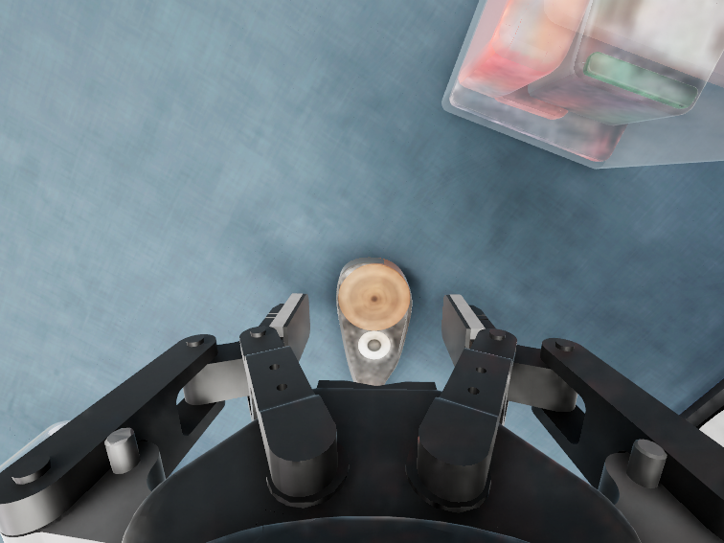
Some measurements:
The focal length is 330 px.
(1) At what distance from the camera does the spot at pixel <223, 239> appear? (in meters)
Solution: Maybe 0.170 m.
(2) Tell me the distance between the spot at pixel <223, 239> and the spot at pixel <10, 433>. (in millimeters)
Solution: The distance is about 197 mm.
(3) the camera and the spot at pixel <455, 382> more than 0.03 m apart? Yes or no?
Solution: Yes
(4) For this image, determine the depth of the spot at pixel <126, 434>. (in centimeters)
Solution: 6.9 cm from the camera.
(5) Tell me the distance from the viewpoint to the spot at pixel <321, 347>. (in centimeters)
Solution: Depth: 18.8 cm.
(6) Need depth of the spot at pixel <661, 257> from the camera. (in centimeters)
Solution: Roughly 16.9 cm from the viewpoint.
